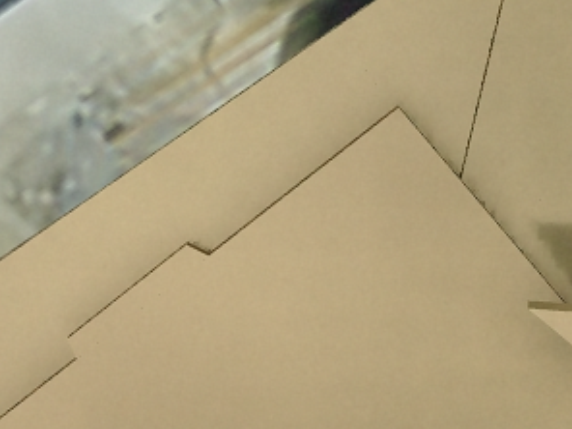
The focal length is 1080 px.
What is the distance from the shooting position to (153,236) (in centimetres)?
19.6

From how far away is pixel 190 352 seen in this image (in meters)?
0.20

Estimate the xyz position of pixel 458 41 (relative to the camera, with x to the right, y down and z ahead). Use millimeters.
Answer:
(29, -29, 181)

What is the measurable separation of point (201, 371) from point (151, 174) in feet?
0.13

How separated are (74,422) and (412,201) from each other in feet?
0.26

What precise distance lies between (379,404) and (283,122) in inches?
2.32

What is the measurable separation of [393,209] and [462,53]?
30 millimetres

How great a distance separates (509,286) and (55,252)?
83 mm

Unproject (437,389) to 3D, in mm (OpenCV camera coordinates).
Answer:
(29, 33, 205)

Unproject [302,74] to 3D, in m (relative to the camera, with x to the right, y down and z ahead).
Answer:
(0.003, -0.024, 0.184)

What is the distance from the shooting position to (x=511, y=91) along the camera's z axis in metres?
0.18

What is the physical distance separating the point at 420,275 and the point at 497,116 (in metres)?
0.03

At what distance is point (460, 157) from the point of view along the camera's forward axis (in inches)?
7.43

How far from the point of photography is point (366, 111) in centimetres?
18.6

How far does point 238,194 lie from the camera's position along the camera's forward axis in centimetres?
19.3

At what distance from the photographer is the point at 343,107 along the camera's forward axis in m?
0.19

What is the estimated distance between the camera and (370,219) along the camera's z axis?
0.630ft

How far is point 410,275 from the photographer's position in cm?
19.6
